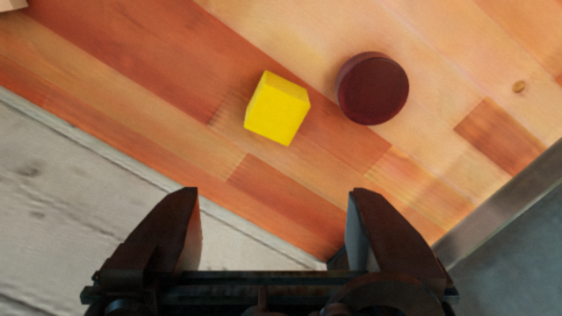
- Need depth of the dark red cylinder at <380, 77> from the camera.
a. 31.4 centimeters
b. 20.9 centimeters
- b.
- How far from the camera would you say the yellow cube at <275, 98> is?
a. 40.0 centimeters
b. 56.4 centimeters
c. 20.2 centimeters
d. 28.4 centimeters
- c.
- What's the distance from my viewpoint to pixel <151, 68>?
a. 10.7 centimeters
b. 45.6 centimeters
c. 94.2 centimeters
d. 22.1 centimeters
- d.
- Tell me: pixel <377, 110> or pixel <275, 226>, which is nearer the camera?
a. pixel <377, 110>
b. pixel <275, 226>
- a.
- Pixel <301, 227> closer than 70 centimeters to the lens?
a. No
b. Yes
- b.
